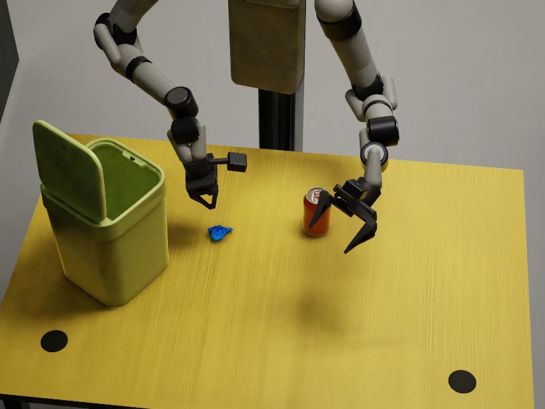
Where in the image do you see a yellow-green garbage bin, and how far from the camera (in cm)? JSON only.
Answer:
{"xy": [128, 196], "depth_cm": 258.4}

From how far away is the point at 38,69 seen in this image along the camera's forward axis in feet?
13.887

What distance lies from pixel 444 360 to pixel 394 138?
496 millimetres

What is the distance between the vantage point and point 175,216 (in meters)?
2.711

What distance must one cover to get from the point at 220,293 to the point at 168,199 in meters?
0.321

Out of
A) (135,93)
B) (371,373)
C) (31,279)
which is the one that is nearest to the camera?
(371,373)

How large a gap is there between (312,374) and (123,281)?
46.0cm

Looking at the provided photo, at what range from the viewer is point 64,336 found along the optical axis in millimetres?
2467

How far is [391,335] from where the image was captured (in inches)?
97.18

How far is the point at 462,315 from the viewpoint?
2506 millimetres

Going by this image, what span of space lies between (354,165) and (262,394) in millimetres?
713

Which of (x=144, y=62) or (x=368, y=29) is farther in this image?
(x=368, y=29)

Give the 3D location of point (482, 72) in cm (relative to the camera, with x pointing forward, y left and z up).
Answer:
(421.4, -78.8, 49.4)

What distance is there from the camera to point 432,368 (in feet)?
7.906

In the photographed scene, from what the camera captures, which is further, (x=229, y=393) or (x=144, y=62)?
(x=144, y=62)

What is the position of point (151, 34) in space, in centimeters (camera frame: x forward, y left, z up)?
(437.4, 46.9, 66.2)

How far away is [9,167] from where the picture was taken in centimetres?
388.1

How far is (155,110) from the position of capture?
407.7 cm
